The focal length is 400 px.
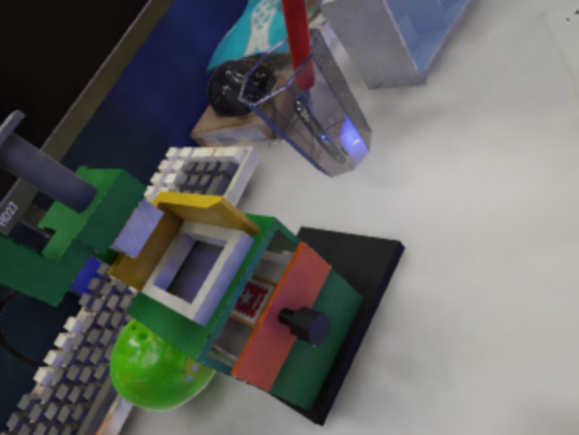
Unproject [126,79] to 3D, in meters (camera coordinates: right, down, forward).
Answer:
(-0.206, -0.169, 0.524)

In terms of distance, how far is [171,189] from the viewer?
1.504 ft

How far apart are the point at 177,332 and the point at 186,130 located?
1.410ft

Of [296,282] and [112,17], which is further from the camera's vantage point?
[112,17]

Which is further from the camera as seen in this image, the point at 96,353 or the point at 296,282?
the point at 96,353

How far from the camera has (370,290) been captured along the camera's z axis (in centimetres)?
26.7

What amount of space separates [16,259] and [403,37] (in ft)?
1.064

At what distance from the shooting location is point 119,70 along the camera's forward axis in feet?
1.257

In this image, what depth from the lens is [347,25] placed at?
0.369m

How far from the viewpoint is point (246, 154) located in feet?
1.423

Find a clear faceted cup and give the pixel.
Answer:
[304,93]

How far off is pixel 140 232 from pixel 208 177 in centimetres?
25.5

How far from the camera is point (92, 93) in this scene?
1.195ft

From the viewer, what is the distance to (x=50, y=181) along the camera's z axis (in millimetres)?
166

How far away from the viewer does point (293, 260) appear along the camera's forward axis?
215mm

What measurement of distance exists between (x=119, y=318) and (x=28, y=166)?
256 millimetres

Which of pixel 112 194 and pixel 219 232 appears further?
pixel 219 232

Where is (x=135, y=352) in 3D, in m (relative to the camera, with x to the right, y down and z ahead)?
(-0.112, 0.099, 0.278)

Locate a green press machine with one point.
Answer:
(174, 271)
